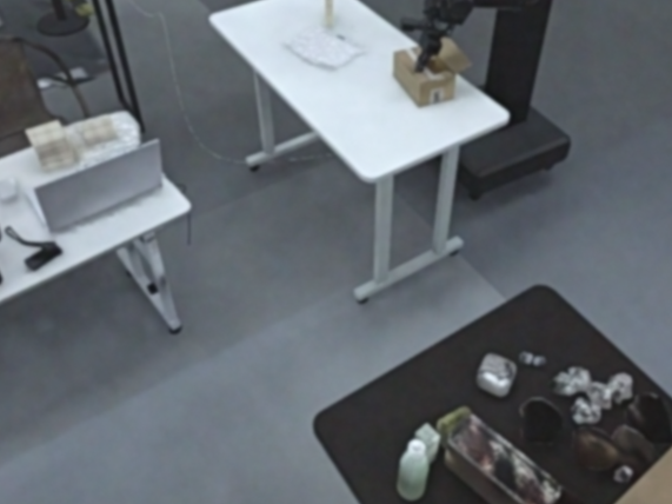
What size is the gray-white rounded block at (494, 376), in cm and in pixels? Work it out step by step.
Real span ≈ 8.7 cm
Edge pixels: (488, 391), (503, 358)
Apparent span = √((503 - 488)² + (391 - 358)²) = 36 px
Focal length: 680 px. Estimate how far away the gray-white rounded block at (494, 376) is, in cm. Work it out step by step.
Distance from the camera = focal length · real span / apparent span = 680 · 8.7 / 36 = 164.3 cm
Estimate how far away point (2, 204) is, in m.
2.111
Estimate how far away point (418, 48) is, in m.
2.441
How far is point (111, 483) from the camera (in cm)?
216.8
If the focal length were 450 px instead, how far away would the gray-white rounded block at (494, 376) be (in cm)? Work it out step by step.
Distance from the camera = focal length · real span / apparent span = 450 · 8.7 / 36 = 108.7 cm
